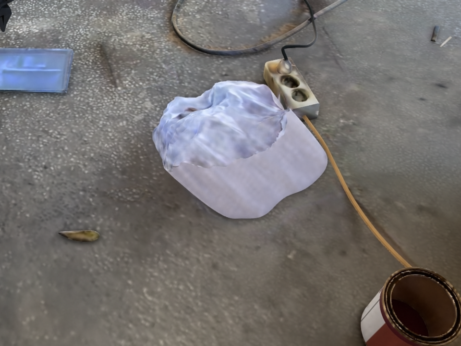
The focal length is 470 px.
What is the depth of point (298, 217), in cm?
86.2
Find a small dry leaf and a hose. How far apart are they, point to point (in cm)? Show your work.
Small dry leaf: at (74, 237), depth ~ 84.0 cm
Hose: at (238, 52), depth ~ 110.2 cm
Difference in the image plane ~ 50.0 cm
Depth difference = 110.2 - 84.0 = 26.2 cm
Straight-line distance = sqrt(difference in the image plane**2 + depth difference**2) = sqrt(50.0**2 + 26.2**2) = 56.4 cm
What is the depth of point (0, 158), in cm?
94.7
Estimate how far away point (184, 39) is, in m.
1.133
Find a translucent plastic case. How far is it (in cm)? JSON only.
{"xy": [35, 67], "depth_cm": 105.2}
